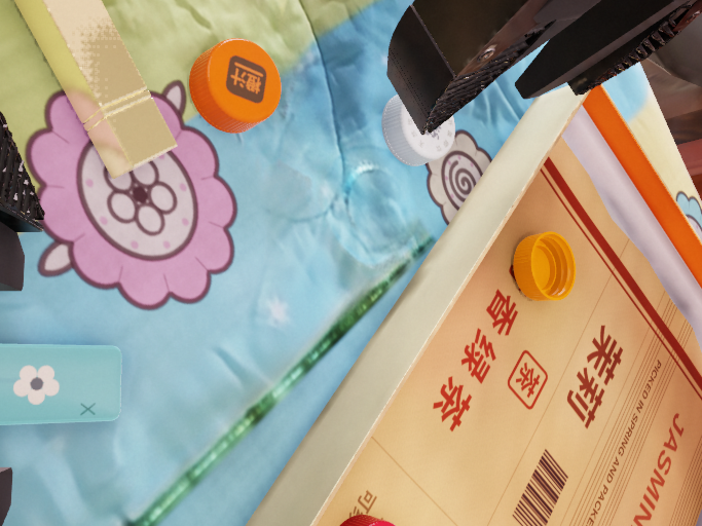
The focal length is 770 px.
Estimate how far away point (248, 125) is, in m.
0.270
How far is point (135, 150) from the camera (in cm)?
23.5
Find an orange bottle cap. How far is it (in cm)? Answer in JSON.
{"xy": [242, 88], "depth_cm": 26.5}
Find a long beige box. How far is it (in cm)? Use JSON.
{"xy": [131, 124], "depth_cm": 23.5}
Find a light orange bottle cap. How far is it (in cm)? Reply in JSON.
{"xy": [532, 262], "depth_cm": 35.3}
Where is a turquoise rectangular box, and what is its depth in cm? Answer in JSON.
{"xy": [81, 379], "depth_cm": 22.6}
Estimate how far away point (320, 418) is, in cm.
28.3
